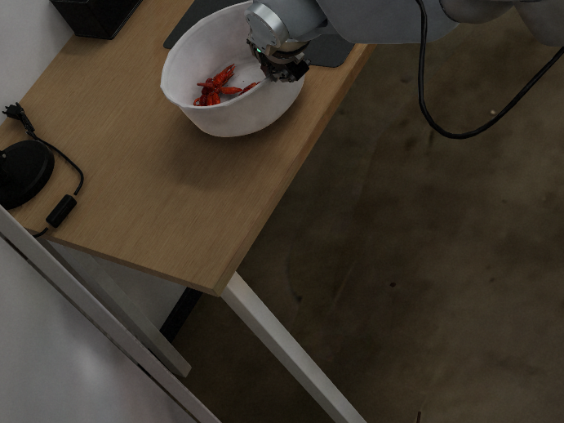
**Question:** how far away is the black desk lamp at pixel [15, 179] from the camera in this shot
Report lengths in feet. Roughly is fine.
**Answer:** 5

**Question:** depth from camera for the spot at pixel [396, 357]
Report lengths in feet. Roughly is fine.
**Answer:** 7

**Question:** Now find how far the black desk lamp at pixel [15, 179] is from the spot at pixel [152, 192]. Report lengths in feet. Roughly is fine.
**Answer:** 1

